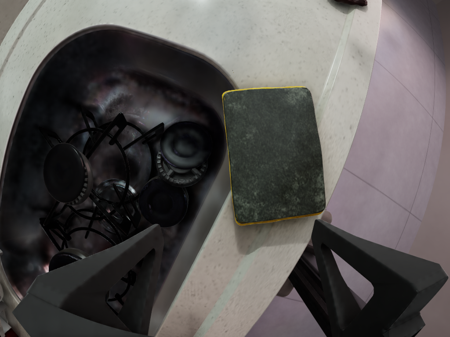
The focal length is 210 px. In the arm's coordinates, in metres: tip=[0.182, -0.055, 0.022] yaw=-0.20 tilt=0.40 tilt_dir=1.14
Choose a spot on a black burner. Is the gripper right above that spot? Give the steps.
Black burner: at (180, 177)
Spot straight below the gripper: (228, 206)
Gap right in the picture: about -0.059 m
Gap up in the picture: about 0.021 m
Picture right, in the arm's axes = (cos(yaw), sin(yaw)) = (cos(-0.20), sin(-0.20)) = (0.980, -0.199)
Picture up, in the arm's axes = (-sin(yaw), cos(yaw)) = (0.199, 0.980)
Move = gap right * picture right + gap up * picture up = -0.059 * (0.980, -0.199) + 0.021 * (0.199, 0.980) = (-0.054, 0.032) m
Goal = tip + move = (0.182, -0.055) + (-0.054, 0.032) = (0.128, -0.023) m
Length of the move = sqrt((-0.054)^2 + 0.032^2) = 0.063 m
Lined up (within 0.02 m)? 0.063 >= 0.02, so no
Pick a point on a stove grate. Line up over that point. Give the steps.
Stove grate: at (120, 123)
Spot straight below the gripper: (228, 206)
Gap right in the picture: about -0.130 m
Gap up in the picture: about 0.094 m
Picture right, in the arm's axes = (cos(yaw), sin(yaw)) = (cos(-0.20), sin(-0.20)) = (0.980, -0.199)
Picture up, in the arm's axes = (-sin(yaw), cos(yaw)) = (0.199, 0.980)
Move = gap right * picture right + gap up * picture up = -0.130 * (0.980, -0.199) + 0.094 * (0.199, 0.980) = (-0.109, 0.118) m
Goal = tip + move = (0.182, -0.055) + (-0.109, 0.118) = (0.073, 0.063) m
Length of the move = sqrt((-0.109)^2 + 0.118^2) = 0.161 m
Lined up to begin with (within 0.02 m)? 0.161 >= 0.02, so no
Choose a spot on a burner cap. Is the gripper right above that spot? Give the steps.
Burner cap: at (56, 173)
Spot straight below the gripper: (228, 206)
Gap right in the picture: about -0.213 m
Gap up in the picture: about 0.034 m
Picture right, in the arm's axes = (cos(yaw), sin(yaw)) = (cos(-0.20), sin(-0.20)) = (0.980, -0.199)
Picture up, in the arm's axes = (-sin(yaw), cos(yaw)) = (0.199, 0.980)
Move = gap right * picture right + gap up * picture up = -0.213 * (0.980, -0.199) + 0.034 * (0.199, 0.980) = (-0.202, 0.076) m
Goal = tip + move = (0.182, -0.055) + (-0.202, 0.076) = (-0.020, 0.021) m
Length of the move = sqrt((-0.202)^2 + 0.076^2) = 0.216 m
Lined up (within 0.02 m)? 0.216 >= 0.02, so no
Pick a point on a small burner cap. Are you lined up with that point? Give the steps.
Small burner cap: at (155, 205)
Spot straight below the gripper: (228, 206)
Gap right in the picture: about -0.099 m
Gap up in the picture: about -0.019 m
Picture right, in the arm's axes = (cos(yaw), sin(yaw)) = (cos(-0.20), sin(-0.20)) = (0.980, -0.199)
Picture up, in the arm's axes = (-sin(yaw), cos(yaw)) = (0.199, 0.980)
Move = gap right * picture right + gap up * picture up = -0.099 * (0.980, -0.199) + (-0.019) * (0.199, 0.980) = (-0.101, 0.001) m
Goal = tip + move = (0.182, -0.055) + (-0.101, 0.001) = (0.081, -0.054) m
Length of the move = sqrt((-0.101)^2 + 0.001^2) = 0.101 m
Lined up (within 0.02 m)? 0.101 >= 0.02, so no
